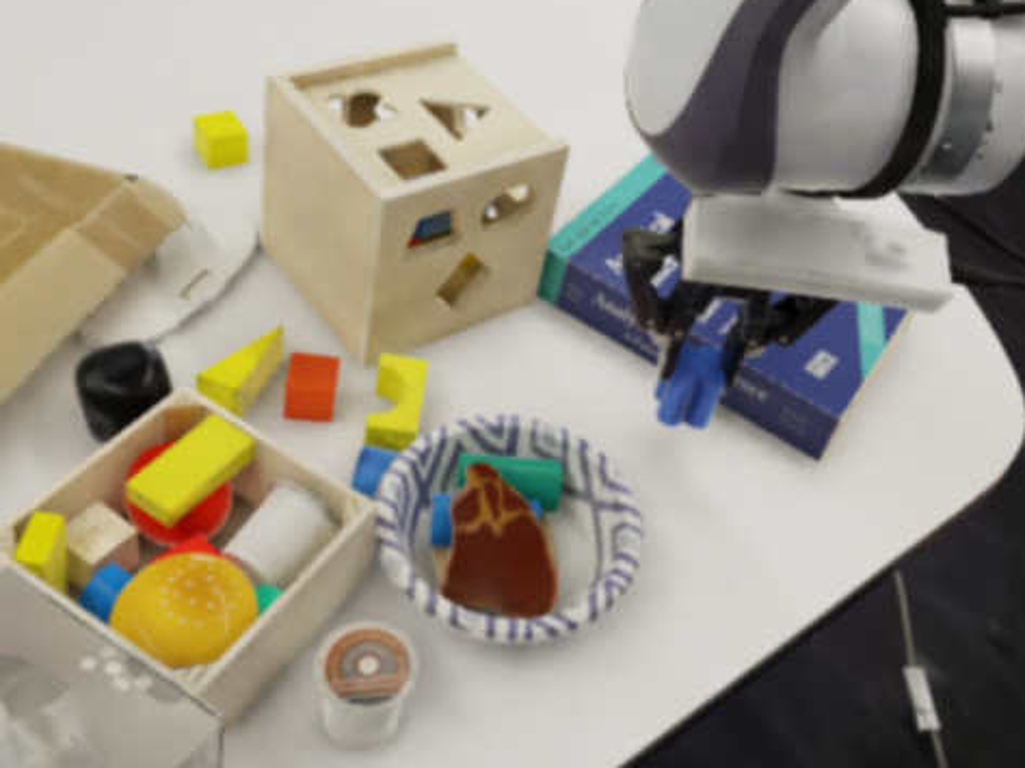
Prompt: How wide does the hand have to open to take the small white cup at (381, 656)?
a) 0.08 m
b) 0.04 m
c) 0.14 m
Response: b

Prompt: Guess the length of the small white cup at (381, 656).
a) 0.06 m
b) 0.12 m
Response: a

Prompt: For my depth test, please say which of the wooden shape sorter box at (312, 234) and the small white cup at (381, 656) is the farther object.
a) the small white cup
b) the wooden shape sorter box
Response: b

Prompt: Before I do anything, I need to know how wide the wooden shape sorter box at (312, 234) is.
a) 0.22 m
b) 0.39 m
c) 0.70 m
d) 1.25 m
Response: a

Prompt: distance the wooden shape sorter box at (312, 234) and the yellow wedge at (228, 386)
a) 0.08 m
b) 0.12 m
Response: b

